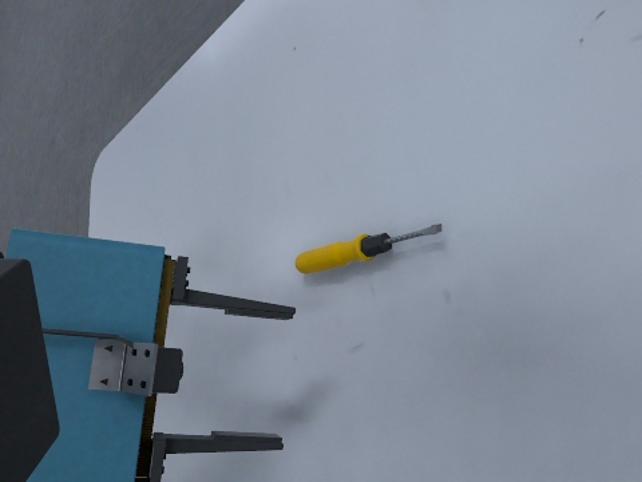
how far is it the point at (x=641, y=228) to the yellow screwdriver handle at (x=316, y=263)
a: 230 mm
b: 127 mm
a: 230 mm

Give me the range from the camera to the point at (x=396, y=161).
a: 704 mm
b: 459 mm
b: 459 mm

Distance, the point at (x=150, y=331) to the point at (x=396, y=161)?
a: 200 mm
b: 116 mm
a: 200 mm

How far are the point at (x=127, y=253) and the point at (x=490, y=40) from each other?
a: 258 mm
b: 911 mm
c: 484 mm
d: 1713 mm
a: 258 mm

Is the point at (x=641, y=228) nearer to the point the photo was taken from than the yellow screwdriver handle at (x=316, y=263)?
a: No
b: Yes
b: Yes

